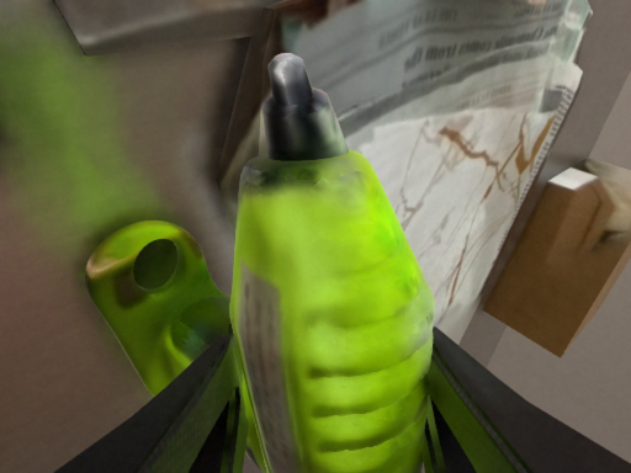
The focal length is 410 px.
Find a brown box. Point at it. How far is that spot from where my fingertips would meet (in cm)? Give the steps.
Where the fingertips would meet: pixel (324, 353), depth ≈ 9.8 cm
Brown box: pixel (558, 291), depth ≈ 54.2 cm
Ahead = object depth − fingertip depth = 54.2 − 9.8 = 44.4 cm
Right of the fingertips ≈ 32.3 cm
Down from the fingertips ≈ 4.5 cm
Total distance = √(ahead² + right² + down²) = √(44.4² + 32.3² + 4.5²) = 55.1 cm
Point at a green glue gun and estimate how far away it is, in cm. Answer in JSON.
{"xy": [307, 344], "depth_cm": 6.6}
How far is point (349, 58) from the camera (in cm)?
18.3
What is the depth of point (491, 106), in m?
0.309
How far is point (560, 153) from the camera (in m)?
0.518
